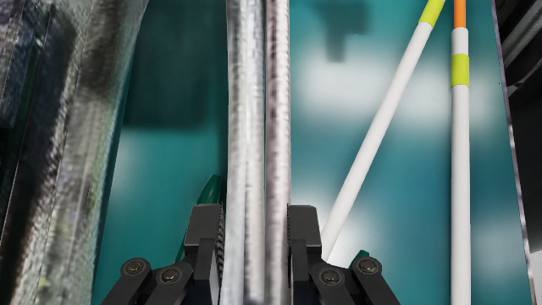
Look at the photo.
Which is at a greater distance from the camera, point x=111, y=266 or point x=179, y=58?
Point x=179, y=58
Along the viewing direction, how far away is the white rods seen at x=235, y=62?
17.3 cm
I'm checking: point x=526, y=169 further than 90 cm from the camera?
No
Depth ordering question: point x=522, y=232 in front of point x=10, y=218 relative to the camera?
No
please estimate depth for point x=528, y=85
36.0 cm
